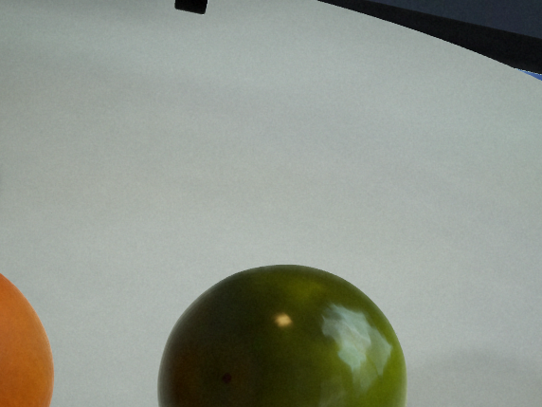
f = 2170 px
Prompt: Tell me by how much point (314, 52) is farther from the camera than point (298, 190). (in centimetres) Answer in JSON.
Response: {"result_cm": 17.2}

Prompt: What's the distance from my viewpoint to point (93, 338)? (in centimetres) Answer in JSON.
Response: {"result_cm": 65.3}

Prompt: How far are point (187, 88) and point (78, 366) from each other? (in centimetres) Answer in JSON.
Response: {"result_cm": 28.3}

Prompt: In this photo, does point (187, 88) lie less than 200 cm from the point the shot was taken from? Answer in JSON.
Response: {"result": true}

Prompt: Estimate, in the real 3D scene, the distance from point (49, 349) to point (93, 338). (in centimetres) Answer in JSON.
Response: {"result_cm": 12.3}

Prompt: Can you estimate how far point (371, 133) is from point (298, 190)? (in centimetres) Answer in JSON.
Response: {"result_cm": 7.6}

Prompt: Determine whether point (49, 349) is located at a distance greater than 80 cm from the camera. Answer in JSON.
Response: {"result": false}

